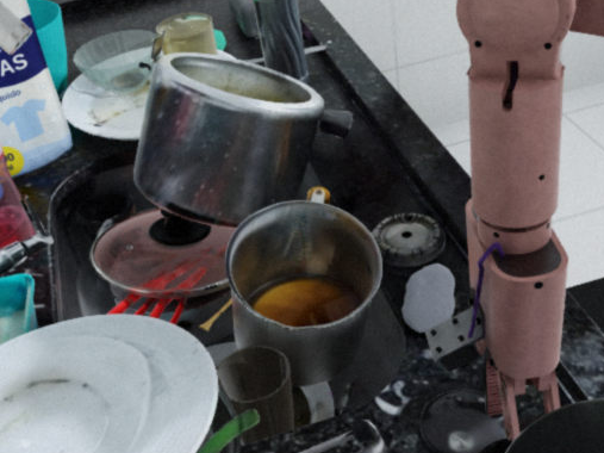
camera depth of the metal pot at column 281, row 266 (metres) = 0.93
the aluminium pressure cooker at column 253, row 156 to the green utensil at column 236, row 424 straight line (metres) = 0.37
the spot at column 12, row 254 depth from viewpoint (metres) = 0.85
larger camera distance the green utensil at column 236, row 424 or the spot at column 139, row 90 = spot at column 139, row 90
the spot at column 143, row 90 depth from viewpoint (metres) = 1.22
